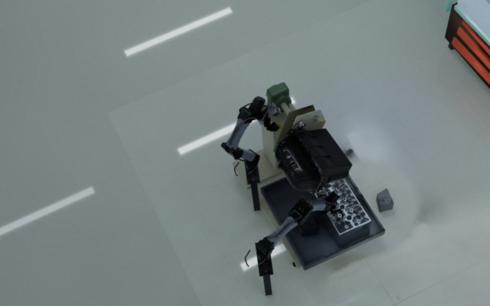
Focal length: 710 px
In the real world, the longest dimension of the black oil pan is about 0.4 meters.
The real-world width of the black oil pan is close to 0.2 meters.
